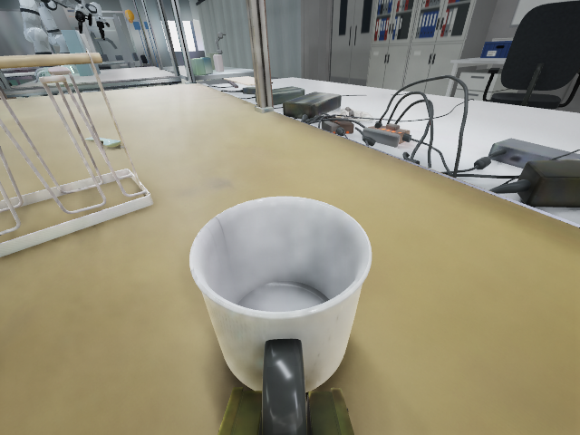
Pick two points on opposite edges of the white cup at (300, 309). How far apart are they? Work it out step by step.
Actual size ≈ 11.5 cm
Edges: (257, 199), (327, 378)
Apparent size = √((327 − 257)² + (378 − 199)²) = 192 px
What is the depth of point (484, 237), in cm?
26.9
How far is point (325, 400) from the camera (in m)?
0.116
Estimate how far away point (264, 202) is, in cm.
17.3
